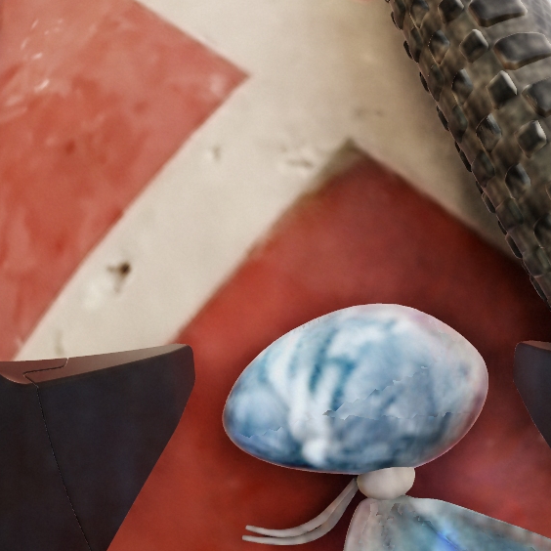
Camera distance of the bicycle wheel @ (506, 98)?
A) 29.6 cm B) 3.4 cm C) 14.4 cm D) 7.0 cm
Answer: D
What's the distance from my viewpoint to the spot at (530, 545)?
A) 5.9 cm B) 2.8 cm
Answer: A
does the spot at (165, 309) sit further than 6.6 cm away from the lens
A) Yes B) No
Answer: A
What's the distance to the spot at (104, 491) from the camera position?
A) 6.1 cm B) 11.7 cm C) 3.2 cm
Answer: A
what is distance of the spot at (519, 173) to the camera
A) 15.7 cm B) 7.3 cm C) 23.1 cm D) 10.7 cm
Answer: B
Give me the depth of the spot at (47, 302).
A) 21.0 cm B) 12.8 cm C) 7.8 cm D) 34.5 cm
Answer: B
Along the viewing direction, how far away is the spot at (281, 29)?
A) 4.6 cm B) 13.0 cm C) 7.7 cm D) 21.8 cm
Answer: B
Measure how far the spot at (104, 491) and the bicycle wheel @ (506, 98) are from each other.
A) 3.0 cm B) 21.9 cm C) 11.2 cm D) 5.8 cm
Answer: C
